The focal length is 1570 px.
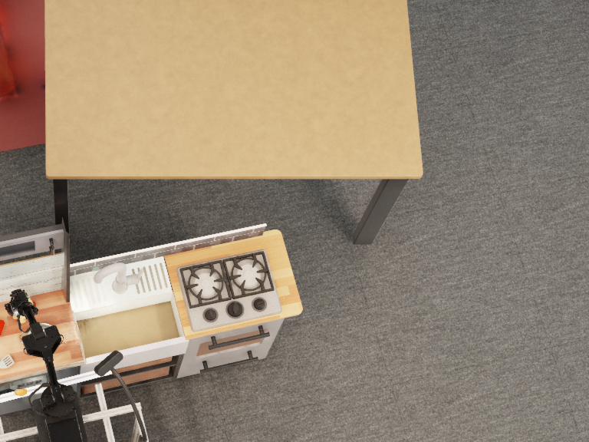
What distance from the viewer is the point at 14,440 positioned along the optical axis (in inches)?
204.12

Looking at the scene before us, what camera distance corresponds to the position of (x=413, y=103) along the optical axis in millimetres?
5037

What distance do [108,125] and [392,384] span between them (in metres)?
1.384

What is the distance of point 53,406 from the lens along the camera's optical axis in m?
4.567

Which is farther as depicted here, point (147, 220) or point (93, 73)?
point (147, 220)

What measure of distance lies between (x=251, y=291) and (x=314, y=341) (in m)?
0.604

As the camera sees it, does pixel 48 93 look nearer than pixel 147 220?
Yes

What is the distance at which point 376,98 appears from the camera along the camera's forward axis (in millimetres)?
5023

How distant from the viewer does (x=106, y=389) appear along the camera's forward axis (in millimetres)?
5274

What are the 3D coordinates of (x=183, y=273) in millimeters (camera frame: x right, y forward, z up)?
(-346, 4911, -164)

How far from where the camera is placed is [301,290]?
18.094ft

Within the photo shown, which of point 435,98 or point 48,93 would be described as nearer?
point 48,93

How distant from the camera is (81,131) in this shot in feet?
15.862

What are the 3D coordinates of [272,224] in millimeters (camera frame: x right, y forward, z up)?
(-78, 5586, -12)

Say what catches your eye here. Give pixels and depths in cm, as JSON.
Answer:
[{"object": "microwave door", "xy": [16, 245], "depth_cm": 441.5}, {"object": "tap spout", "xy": [122, 269], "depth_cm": 468.6}]

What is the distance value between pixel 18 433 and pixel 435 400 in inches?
59.74

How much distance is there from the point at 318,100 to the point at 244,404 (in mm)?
1093

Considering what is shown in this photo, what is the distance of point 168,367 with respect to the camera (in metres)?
5.228
